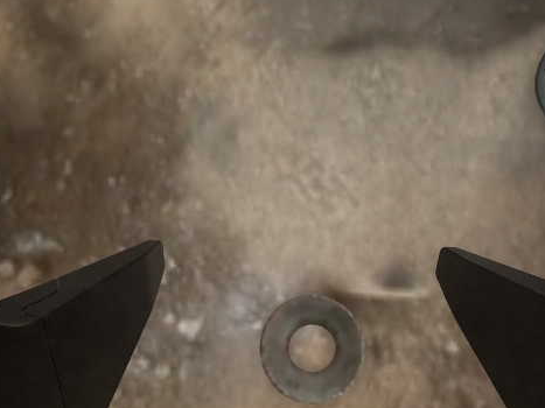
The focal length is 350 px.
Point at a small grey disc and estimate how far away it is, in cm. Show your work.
Pixel: (344, 346)
Opposite edges: (287, 300), (336, 397)
Size in pixels = √((336 - 287)² + (397 - 300)²) = 109 px
Real size ≈ 5.6 cm
Distance from the camera = focal length × real size / size in pixels = 350 × 5.6 / 109 = 18.0 cm
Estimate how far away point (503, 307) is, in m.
0.08
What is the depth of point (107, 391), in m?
0.08
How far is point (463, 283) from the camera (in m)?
0.10
